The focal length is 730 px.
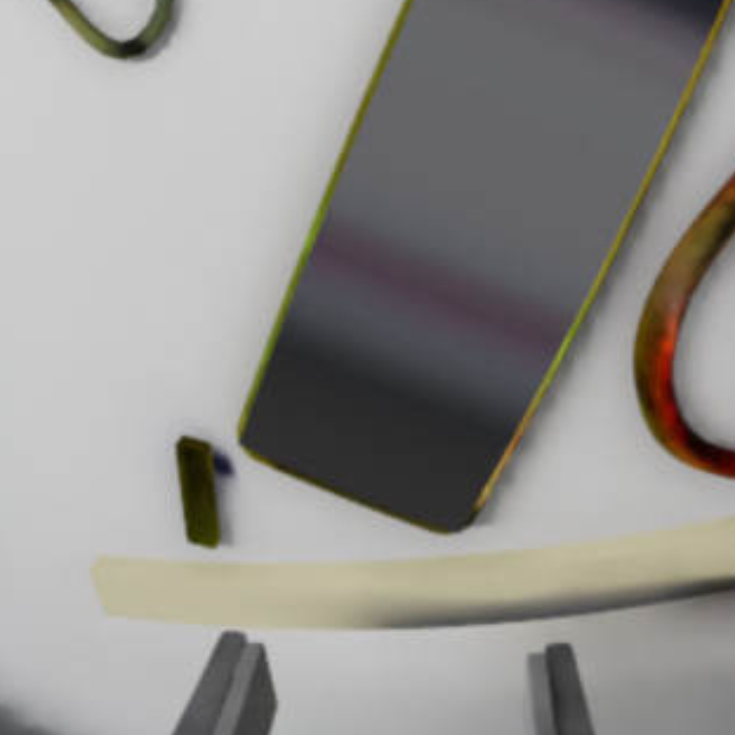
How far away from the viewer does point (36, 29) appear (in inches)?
6.72

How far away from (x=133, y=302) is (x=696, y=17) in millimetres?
161

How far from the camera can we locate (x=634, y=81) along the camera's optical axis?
0.141m

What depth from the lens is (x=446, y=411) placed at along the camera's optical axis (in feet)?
0.593

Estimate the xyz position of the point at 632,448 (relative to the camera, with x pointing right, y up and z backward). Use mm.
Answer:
(70, -24, -188)

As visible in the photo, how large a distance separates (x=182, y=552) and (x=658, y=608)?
0.487 ft

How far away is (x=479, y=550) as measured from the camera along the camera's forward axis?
0.210 metres

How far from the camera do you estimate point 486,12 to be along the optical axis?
0.141 metres

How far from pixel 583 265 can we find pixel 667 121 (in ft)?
0.124

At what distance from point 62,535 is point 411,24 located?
202 millimetres

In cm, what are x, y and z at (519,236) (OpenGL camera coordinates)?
(3.4, 2.9, -16.0)

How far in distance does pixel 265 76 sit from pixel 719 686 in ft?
0.792

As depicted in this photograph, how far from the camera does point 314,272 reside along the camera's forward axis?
0.172m

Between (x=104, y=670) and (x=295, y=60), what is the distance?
0.240 metres

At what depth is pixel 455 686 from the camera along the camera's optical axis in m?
0.236

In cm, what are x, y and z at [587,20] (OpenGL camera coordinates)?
(4.7, 7.3, -13.7)

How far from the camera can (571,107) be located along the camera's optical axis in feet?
0.478

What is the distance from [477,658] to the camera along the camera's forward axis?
22.9 cm
